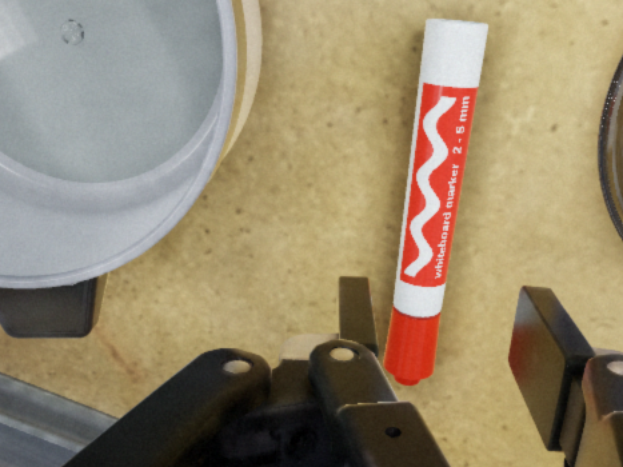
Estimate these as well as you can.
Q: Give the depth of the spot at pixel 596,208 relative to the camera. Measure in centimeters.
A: 22.7 cm.
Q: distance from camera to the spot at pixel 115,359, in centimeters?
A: 26.3 cm.
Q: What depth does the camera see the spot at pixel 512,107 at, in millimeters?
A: 220 mm.
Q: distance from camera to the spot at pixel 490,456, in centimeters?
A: 26.2 cm.
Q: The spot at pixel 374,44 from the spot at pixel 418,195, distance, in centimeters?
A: 4.9 cm.
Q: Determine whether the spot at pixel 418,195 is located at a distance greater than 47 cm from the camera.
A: No.
